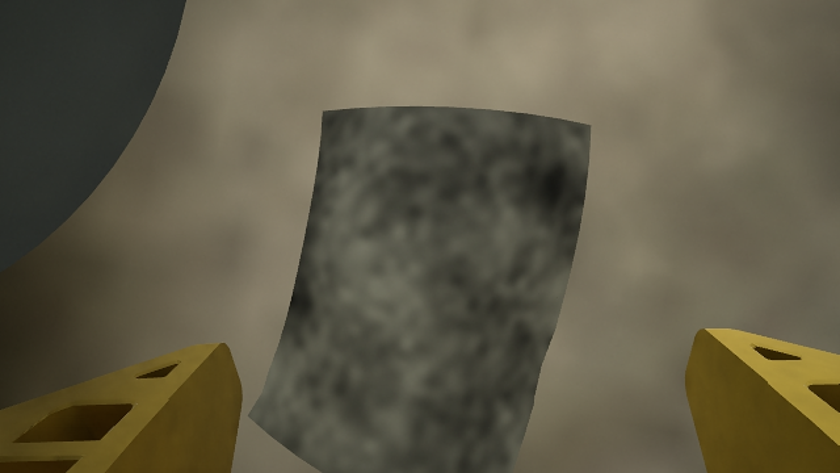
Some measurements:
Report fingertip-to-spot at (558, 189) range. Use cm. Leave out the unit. 3.5
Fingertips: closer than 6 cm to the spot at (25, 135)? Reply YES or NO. NO
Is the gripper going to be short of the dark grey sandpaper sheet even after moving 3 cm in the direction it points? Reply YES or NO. NO
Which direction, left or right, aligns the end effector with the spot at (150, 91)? left
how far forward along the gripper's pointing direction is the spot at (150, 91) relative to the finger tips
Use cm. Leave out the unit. 3.9
